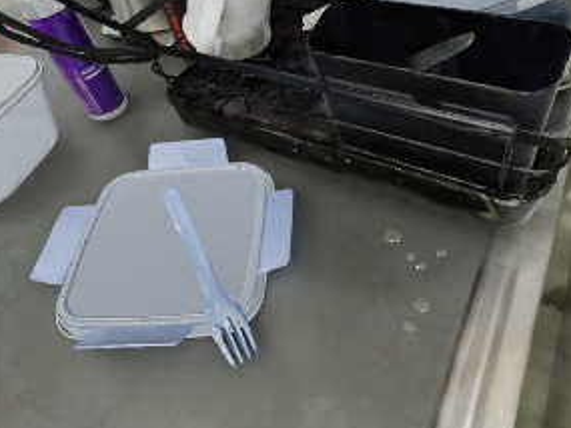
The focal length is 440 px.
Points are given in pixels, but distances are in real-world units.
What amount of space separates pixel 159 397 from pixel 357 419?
137mm

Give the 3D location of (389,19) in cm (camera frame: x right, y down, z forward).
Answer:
(7.2, -13.4, 29.0)

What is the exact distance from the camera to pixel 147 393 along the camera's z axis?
1.063ft

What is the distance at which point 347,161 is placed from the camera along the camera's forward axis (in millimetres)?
367

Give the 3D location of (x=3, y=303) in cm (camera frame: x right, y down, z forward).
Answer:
(-23.9, 7.4, 39.6)

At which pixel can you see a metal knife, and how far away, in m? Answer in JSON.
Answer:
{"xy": [433, 59], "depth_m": 0.236}

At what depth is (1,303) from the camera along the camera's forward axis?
39.6 cm

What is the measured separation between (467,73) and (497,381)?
20.3 centimetres

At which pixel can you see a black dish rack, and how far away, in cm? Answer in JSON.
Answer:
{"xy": [321, 87], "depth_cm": 30.2}

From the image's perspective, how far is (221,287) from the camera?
1.122ft

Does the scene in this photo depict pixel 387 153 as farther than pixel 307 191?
No

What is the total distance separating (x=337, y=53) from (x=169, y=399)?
27.6 centimetres

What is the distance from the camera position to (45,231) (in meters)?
0.44

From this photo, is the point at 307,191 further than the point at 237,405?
Yes

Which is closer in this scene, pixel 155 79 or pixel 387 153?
pixel 387 153

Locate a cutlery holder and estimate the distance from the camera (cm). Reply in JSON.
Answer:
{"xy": [493, 75], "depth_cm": 28.2}

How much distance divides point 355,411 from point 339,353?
1.51 inches

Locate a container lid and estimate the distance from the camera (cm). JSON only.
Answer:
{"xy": [151, 285], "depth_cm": 36.2}

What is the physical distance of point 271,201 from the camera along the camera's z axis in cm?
38.7

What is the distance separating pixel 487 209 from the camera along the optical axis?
31.9 centimetres

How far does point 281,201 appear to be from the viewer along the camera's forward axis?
382mm
